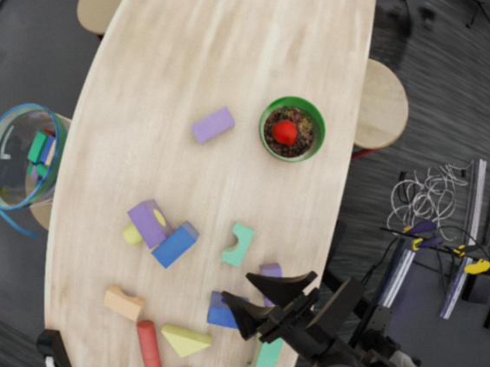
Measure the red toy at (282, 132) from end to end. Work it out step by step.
Actual span: about 4.4 cm
Edges: (271, 132), (296, 132)
Span in the image = 296 - 271 = 25 px
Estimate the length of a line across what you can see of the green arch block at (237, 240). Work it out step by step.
Actual span: about 7.8 cm
Edges: (228, 263), (245, 224)
Span in the image = sqrt((245 - 228)^2 + (263 - 224)^2) = 43 px
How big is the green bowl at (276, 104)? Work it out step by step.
Actual span: about 11.9 cm
Edges: (292, 96), (292, 161)
Span in the image = 161 - 96 = 65 px
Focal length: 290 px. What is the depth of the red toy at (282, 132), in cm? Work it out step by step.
Distance = focal length * actual span / span in the image = 290 * 4.4 / 25 = 51.0 cm
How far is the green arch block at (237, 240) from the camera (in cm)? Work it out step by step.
Distance = focal length * actual span / span in the image = 290 * 7.8 / 43 = 52.6 cm
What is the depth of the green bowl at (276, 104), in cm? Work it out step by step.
Distance = focal length * actual span / span in the image = 290 * 11.9 / 65 = 53.1 cm
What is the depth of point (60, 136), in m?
0.535
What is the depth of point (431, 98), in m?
1.790
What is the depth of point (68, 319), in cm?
46.8
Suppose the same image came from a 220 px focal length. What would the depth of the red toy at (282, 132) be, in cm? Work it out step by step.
Distance = focal length * actual span / span in the image = 220 * 4.4 / 25 = 38.7 cm
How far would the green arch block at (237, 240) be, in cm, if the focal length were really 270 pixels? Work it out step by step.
Distance = focal length * actual span / span in the image = 270 * 7.8 / 43 = 49.0 cm
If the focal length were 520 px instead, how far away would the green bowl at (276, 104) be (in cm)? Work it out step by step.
Distance = focal length * actual span / span in the image = 520 * 11.9 / 65 = 95.2 cm
